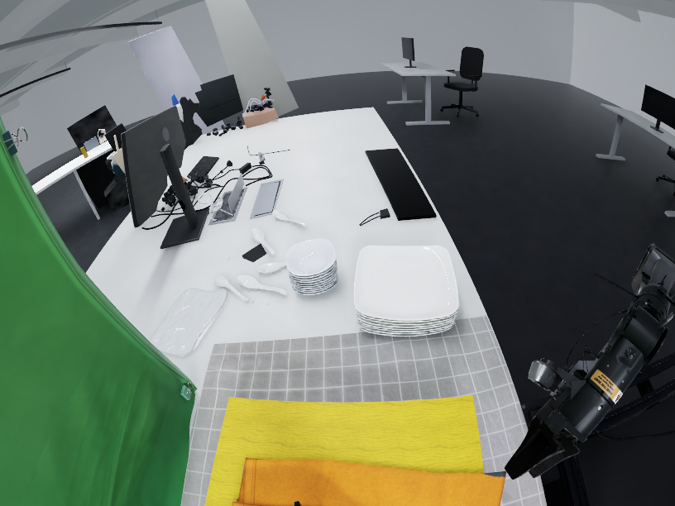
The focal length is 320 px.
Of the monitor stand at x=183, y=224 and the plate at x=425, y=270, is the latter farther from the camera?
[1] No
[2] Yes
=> 1
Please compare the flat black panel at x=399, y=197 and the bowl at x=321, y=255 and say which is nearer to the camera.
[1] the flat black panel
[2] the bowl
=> 2
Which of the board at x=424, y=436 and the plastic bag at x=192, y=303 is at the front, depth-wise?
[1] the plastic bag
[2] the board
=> 2
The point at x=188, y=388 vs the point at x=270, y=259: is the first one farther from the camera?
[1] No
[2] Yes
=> 1
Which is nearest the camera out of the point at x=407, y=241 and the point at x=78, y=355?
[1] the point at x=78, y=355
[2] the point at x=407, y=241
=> 1
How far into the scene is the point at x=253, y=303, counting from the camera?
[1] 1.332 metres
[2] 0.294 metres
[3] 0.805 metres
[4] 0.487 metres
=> 3
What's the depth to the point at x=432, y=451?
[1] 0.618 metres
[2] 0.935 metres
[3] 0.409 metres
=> 3
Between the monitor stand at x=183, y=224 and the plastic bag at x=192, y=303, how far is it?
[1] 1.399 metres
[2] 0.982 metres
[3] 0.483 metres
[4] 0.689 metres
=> 3
